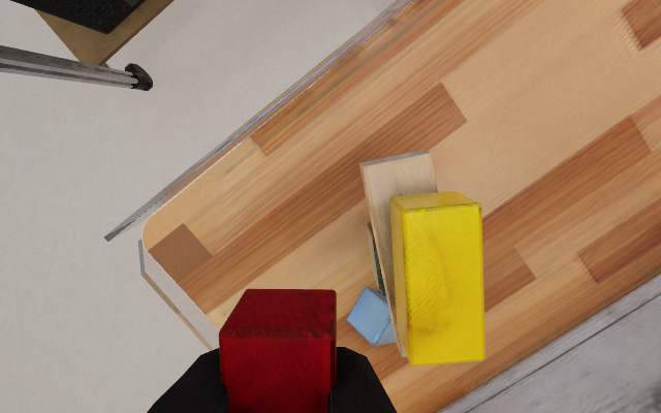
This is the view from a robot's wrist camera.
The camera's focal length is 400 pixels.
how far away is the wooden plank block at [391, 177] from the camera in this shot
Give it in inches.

7

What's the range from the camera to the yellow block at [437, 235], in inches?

6

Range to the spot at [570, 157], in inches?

10

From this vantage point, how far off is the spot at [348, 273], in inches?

11

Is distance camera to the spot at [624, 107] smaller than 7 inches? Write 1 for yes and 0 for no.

0

